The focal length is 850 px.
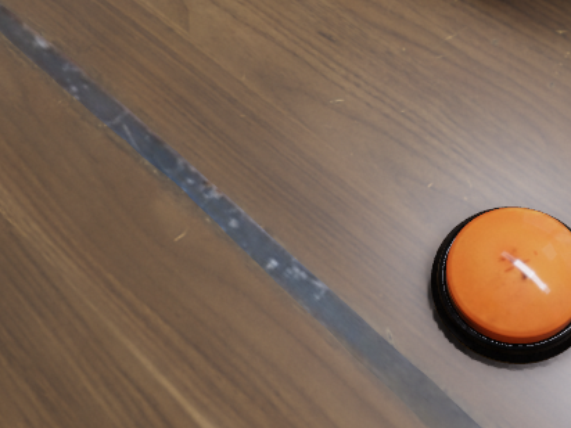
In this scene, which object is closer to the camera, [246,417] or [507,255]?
[507,255]

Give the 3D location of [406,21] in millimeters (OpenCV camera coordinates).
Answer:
(80, -127, 559)

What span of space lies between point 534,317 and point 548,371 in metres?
0.04

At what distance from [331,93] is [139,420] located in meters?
0.24

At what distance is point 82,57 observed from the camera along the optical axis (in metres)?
0.60

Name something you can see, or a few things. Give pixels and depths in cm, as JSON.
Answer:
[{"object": "orange button", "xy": [541, 284], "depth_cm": 44.3}]

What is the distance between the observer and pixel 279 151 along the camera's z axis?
1.783 ft

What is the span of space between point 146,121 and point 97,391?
0.595 feet

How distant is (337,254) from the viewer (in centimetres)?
51.3

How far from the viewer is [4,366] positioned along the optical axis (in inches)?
20.76

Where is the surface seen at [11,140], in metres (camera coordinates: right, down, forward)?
(-0.192, -0.052, 0.584)

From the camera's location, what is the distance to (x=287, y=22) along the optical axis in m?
0.57

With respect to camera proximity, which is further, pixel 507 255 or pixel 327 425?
pixel 327 425

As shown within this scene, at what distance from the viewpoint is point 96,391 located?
511mm

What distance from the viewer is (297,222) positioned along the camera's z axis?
0.53 m

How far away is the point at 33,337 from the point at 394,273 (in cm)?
22.9

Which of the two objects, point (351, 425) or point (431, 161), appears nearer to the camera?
point (351, 425)

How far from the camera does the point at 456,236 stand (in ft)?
1.54
